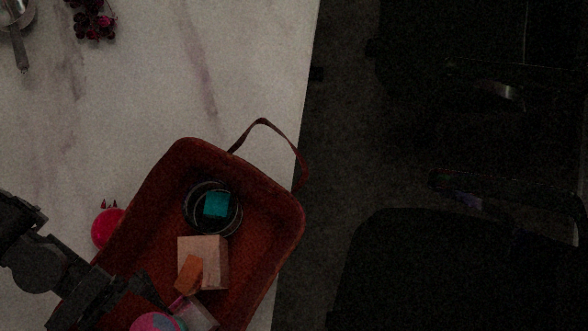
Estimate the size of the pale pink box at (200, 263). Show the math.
True size ≈ 8.3 cm
Endpoints: (199, 235), (201, 289)
Size in the image = √((201 - 199)² + (289 - 235)²) = 54 px
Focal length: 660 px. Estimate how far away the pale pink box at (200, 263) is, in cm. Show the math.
Depth = focal length × true size / size in the image = 660 × 8.3 / 54 = 101.4 cm
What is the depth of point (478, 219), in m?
1.418
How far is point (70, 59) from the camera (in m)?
1.220
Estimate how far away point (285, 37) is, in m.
1.210
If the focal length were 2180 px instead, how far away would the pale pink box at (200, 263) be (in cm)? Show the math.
Depth = focal length × true size / size in the image = 2180 × 8.3 / 54 = 335.1 cm
